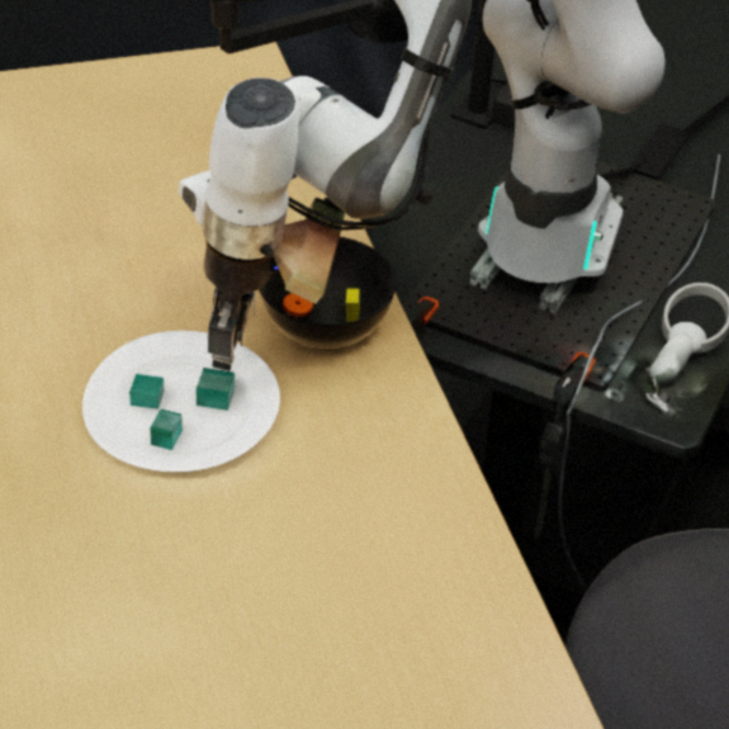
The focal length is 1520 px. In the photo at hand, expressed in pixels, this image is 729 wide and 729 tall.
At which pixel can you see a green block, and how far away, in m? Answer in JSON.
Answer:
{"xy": [171, 429], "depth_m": 1.721}

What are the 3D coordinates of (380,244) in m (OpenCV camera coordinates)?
(0.024, -0.174, 2.195)

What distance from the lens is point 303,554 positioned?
5.376 feet

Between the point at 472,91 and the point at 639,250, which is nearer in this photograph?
the point at 639,250

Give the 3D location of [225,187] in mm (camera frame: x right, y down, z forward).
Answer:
(-142, -181, 1546)

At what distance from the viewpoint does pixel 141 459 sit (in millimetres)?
1709

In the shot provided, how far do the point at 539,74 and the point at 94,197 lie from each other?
63.0 cm

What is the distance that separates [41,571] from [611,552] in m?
1.354

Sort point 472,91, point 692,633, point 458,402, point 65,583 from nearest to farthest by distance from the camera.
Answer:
point 65,583, point 692,633, point 472,91, point 458,402

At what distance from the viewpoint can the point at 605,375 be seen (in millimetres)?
1996

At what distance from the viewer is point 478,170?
91.70 inches

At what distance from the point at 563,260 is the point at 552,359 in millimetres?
136

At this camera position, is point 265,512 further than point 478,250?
No

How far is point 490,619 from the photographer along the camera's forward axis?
1589 mm

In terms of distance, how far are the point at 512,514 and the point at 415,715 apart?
1000 millimetres

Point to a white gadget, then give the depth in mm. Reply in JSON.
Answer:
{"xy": [673, 351], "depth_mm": 2003}

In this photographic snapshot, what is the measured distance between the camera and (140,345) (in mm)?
1832

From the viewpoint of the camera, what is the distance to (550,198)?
196.9 centimetres

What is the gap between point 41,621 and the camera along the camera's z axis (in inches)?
61.29
